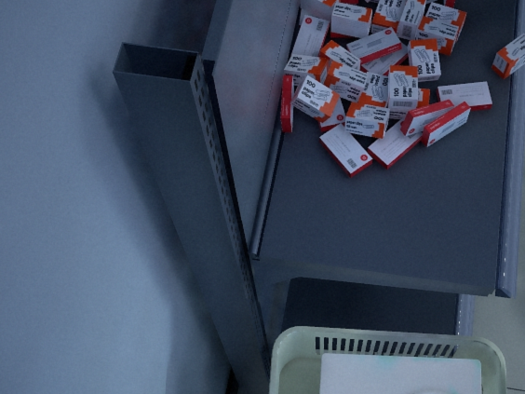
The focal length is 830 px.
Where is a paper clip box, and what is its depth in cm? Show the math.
Location: (326, 99)
Edges: (297, 88), (333, 110)
Span in pixels = √((333 - 297)² + (110 - 88)²) = 42 px
Actual span ≈ 5.5 cm
Depth = focal length · actual span / span in pixels = 830 · 5.5 / 42 = 108.7 cm
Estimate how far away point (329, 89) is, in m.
1.08
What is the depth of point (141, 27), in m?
0.82
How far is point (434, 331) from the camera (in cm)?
142.3
